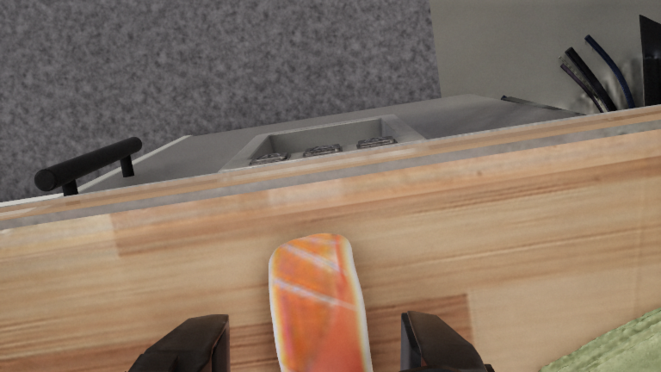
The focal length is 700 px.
Q1. offset fingertips→point x=632, y=279, gripper frame, all three axes
A1. 110 mm right, 9 mm up, 38 mm forward

Q2. Give the lateral move that would center the gripper on point x=472, y=225.
A2. 54 mm right

Q3. In the left-right direction, how far is point x=9, y=233 from the fingers?
A3. 105 mm left

Q4. How deep is point x=9, y=233 relative to the fingertips, in the gripper's pointing direction?
A4. 38 mm

Q5. How far in front of the tool tip does point x=472, y=225 sit along the gripper's axis, ignoring sideways offset?
A5. 38 mm

